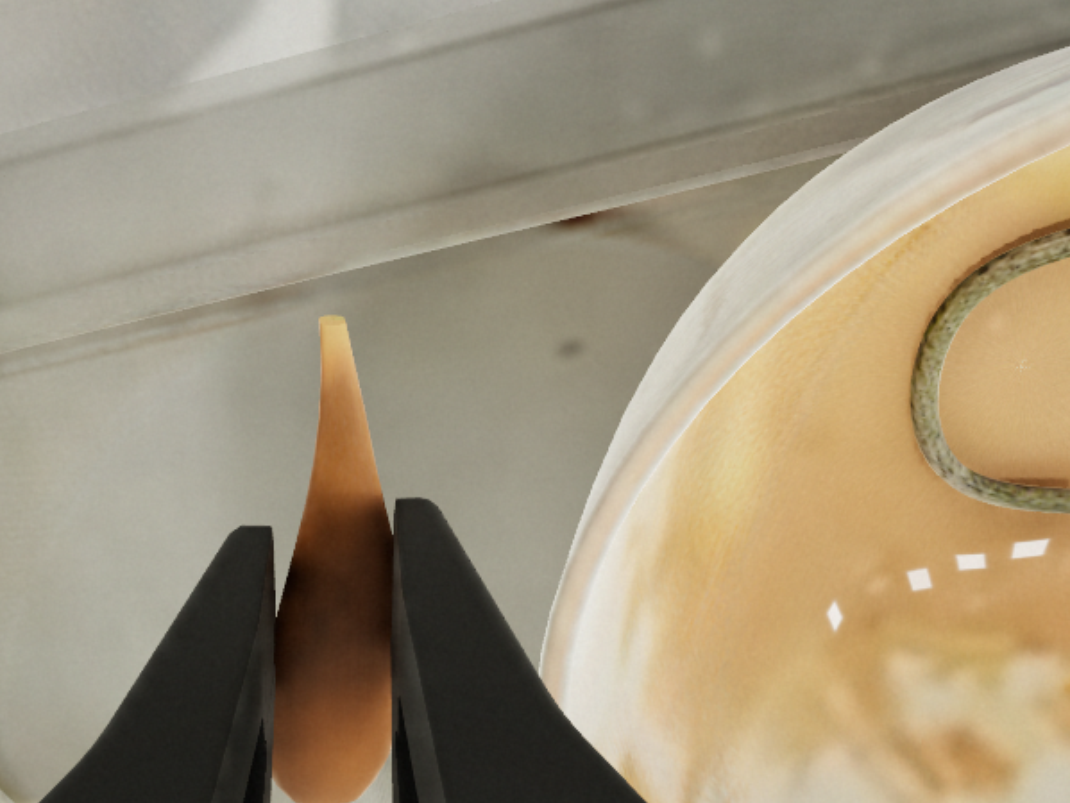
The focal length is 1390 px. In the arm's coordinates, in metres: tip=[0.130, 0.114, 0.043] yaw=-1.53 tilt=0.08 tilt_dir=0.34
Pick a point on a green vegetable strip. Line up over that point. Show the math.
Green vegetable strip: pixel (922, 390)
Spot straight below the gripper: (360, 78)
Error right in the picture: about 0.092 m
Error up in the picture: about -0.049 m
Picture right, in the arm's axes = (cos(yaw), sin(yaw)) = (cos(-1.53), sin(-1.53)) = (0.041, -0.999)
Picture up, in the arm's axes = (-sin(yaw), cos(yaw)) = (0.999, 0.041)
Move = error right * picture right + error up * picture up = 0.092 * (0.041, -0.999) + (-0.049) * (0.999, 0.041) = (-0.045, -0.094) m
Target = tip + move = (0.130, 0.114) + (-0.045, -0.094) = (0.085, 0.020) m
Length of the move = sqrt((-0.045)^2 + (-0.094)^2) = 0.104 m
Lined up already (within 0.02 m)? 0.104 >= 0.02, so no
